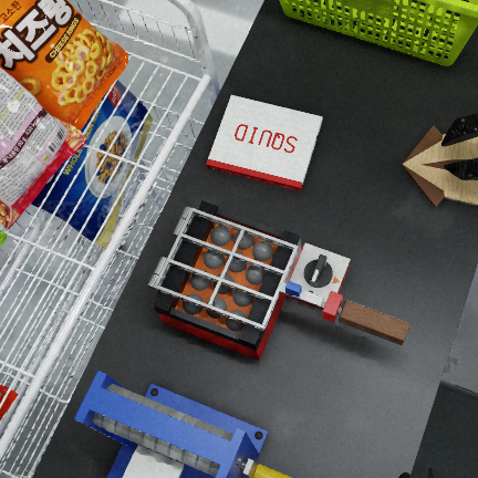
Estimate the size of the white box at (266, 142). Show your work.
True span ≈ 14.0 cm
Endpoints: (218, 130), (311, 154)
Span in the image = √((311 − 218)² + (154 − 130)²) = 96 px
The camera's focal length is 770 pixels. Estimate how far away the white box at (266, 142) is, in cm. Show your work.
Depth = focal length × true span / span in the image = 770 × 14.0 / 96 = 112.3 cm
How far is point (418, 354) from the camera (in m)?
1.000
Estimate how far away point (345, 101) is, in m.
1.140
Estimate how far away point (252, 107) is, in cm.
112.3
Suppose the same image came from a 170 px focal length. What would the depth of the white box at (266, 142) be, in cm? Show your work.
Depth = focal length × true span / span in the image = 170 × 14.0 / 96 = 24.8 cm
